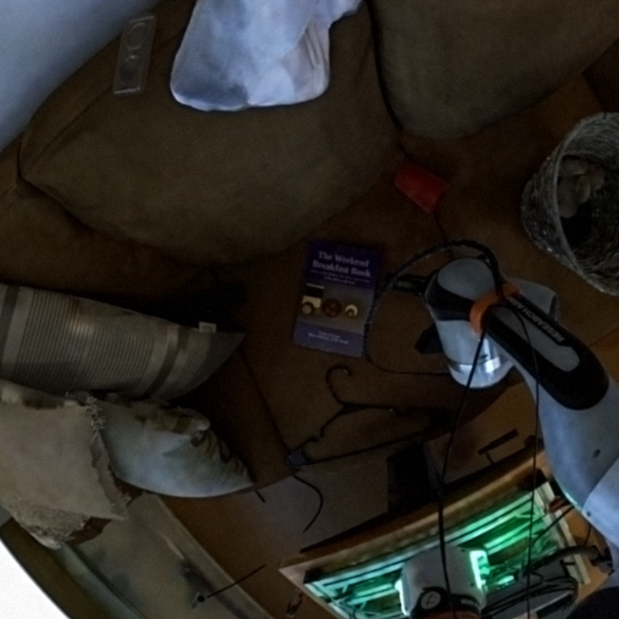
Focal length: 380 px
The range from the camera to the cream pillow at 47,433 is 0.512 m.
The depth offset of the grey striped pillow at 122,345 relative to the grey wicker basket at 537,217 is 0.119 m.
The image puts the clear plastic case at 134,52 at a depth of 0.350 m.
Seen from the camera, the black plastic hanger at 437,417 lies at a depth of 0.815 m.
A string stretched from the clear plastic case at 134,52 to the cream pillow at 47,433 would measure 0.603 m.
Comparing how far the spot at 41,272 and the spot at 289,526 are from the camera, the farther is the spot at 289,526.
The z-distance from the camera to the spot at 187,559 is 1.571 m.
